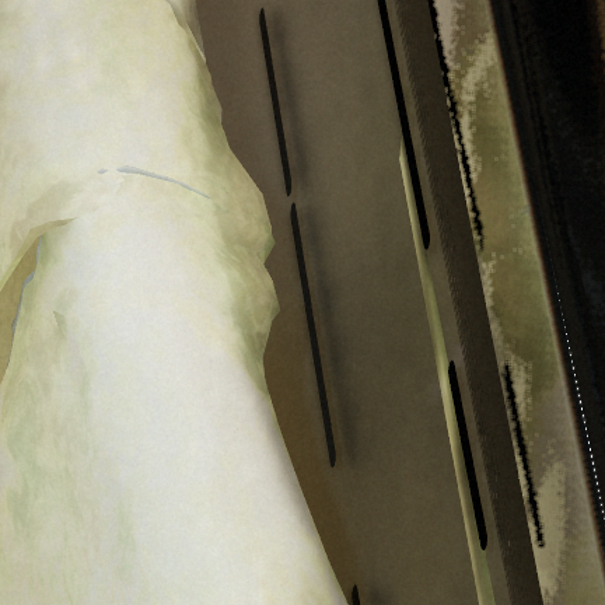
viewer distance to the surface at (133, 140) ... 59.8 centimeters
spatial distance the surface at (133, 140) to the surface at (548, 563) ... 13.2 centimeters
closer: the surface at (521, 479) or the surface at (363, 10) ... The surface at (521, 479)
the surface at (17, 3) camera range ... 61.5 centimeters
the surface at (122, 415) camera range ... 56.9 centimeters
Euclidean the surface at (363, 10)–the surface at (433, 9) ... 4.1 centimeters
